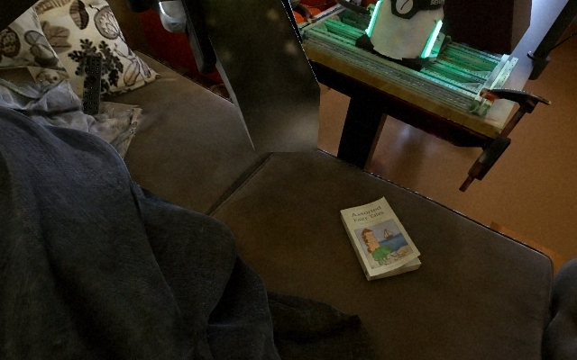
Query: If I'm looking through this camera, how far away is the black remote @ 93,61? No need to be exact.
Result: 39 in
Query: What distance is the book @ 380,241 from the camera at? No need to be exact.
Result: 30 in
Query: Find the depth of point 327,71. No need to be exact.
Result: 34 in
